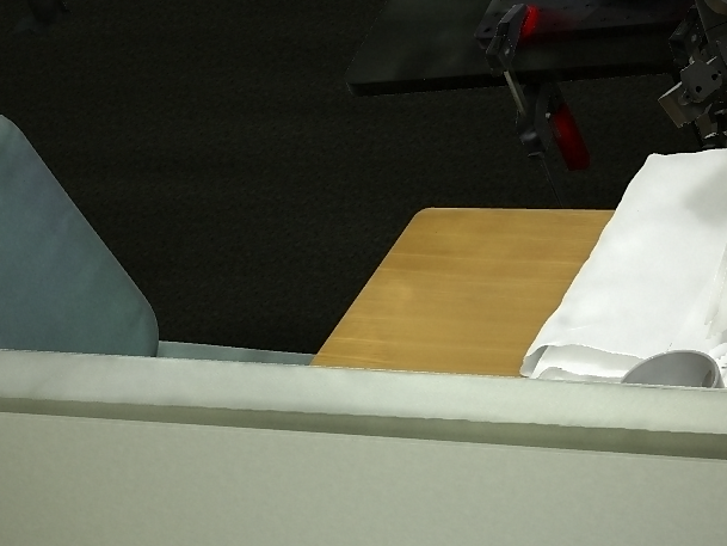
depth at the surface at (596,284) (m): 3.22
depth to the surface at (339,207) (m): 4.91
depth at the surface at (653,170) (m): 3.31
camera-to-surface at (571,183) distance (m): 4.76
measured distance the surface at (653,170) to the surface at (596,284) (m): 0.16
